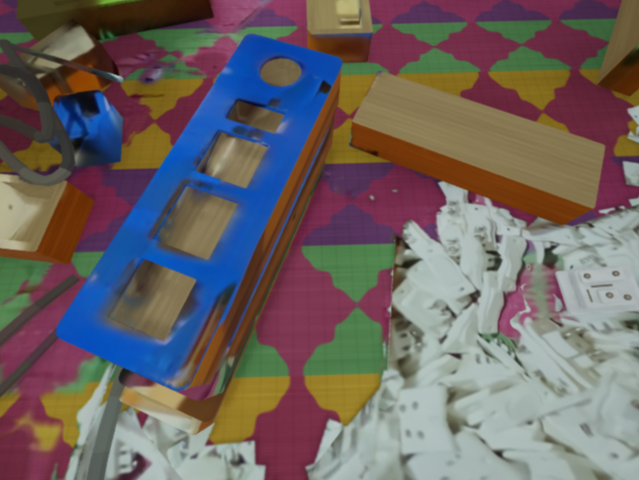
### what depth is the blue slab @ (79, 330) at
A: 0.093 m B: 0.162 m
B: 0.162 m

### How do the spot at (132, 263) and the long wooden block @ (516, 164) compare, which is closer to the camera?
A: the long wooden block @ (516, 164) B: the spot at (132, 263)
B: the spot at (132, 263)

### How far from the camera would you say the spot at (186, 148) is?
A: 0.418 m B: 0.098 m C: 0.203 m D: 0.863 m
C: 0.203 m

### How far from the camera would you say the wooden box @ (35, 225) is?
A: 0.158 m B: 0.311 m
B: 0.311 m

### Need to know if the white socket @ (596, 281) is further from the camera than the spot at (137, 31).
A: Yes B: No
B: No

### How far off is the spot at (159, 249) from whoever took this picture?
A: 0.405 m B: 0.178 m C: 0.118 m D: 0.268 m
B: 0.178 m

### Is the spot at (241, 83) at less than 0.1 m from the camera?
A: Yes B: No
B: No

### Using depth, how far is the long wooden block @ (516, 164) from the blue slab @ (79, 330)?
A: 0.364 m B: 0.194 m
A: 0.364 m

